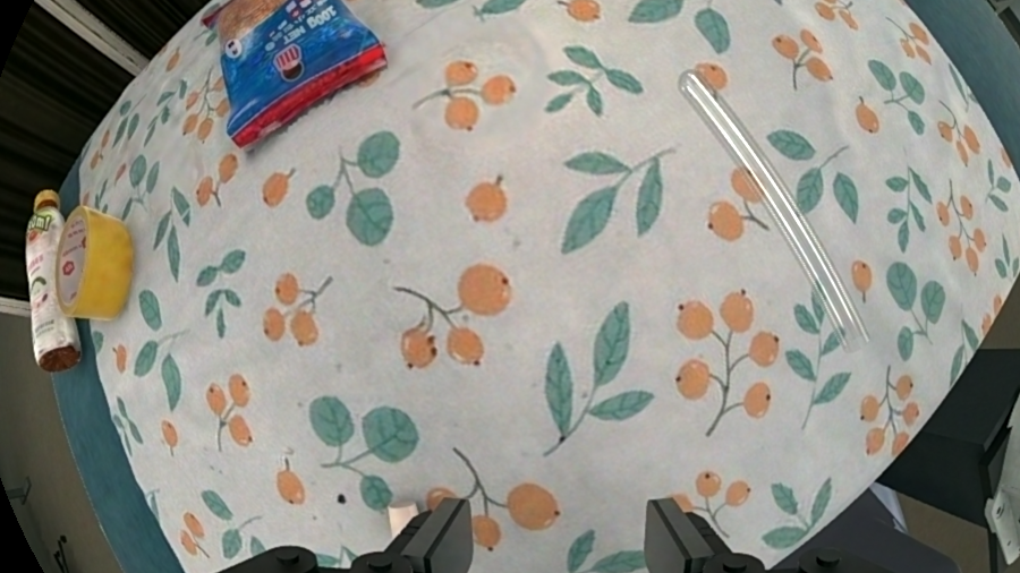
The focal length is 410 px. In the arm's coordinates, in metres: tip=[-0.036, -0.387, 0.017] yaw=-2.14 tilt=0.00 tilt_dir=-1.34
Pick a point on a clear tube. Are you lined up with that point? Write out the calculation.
Clear tube: pixel (705, 97)
Going straight down, the gripper lands at: (559, 438)
Offset right in the image ≈ 0.086 m
Offset up in the image ≈ 0.189 m
Image right, in the arm's axes = (cos(yaw), sin(yaw)) = (cos(-2.14), sin(-2.14)) = (-0.539, -0.842)
Image up, in the arm's axes = (-sin(yaw), cos(yaw)) = (0.842, -0.539)
Move = offset right × image right + offset up × image up = 0.086 × (-0.539, -0.842) + 0.189 × (0.842, -0.539) = (0.113, -0.174) m
Goal = tip + move = (-0.036, -0.387) + (0.113, -0.174) = (0.077, -0.561) m
Distance to move = √(0.113² + (-0.174)²) = 0.207 m
Lined up (within 0.02 m)? 0.207 ≥ 0.02, so no
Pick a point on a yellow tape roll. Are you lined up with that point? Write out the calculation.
Yellow tape roll: pixel (108, 270)
Going straight down, the gripper lands at: (559, 438)
Offset right in the image ≈ -0.376 m
Offset up in the image ≈ 0.090 m
Image right, in the arm's axes = (cos(yaw), sin(yaw)) = (cos(-2.14), sin(-2.14)) = (-0.539, -0.842)
Image up, in the arm's axes = (-sin(yaw), cos(yaw)) = (0.842, -0.539)
Move = offset right × image right + offset up × image up = -0.376 × (-0.539, -0.842) + 0.090 × (0.842, -0.539) = (0.278, 0.268) m
Goal = tip + move = (-0.036, -0.387) + (0.278, 0.268) = (0.242, -0.119) m
Distance to move = √(0.278² + 0.268²) = 0.386 m
Lined up (within 0.02 m)? 0.386 ≥ 0.02, so no
